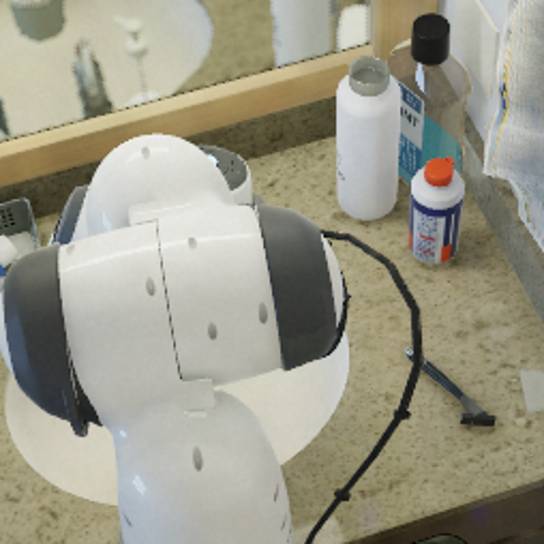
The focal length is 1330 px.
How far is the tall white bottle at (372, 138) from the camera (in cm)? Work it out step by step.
Actual size ≈ 7.5 cm
Edge pixels: (336, 138), (397, 138)
Size in pixels = 397 − 336 = 61 px
Depth = focal length × actual size / size in pixels = 1330 × 7.5 / 61 = 163.5 cm
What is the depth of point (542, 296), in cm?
159.6
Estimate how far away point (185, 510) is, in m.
0.78
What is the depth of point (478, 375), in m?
1.58
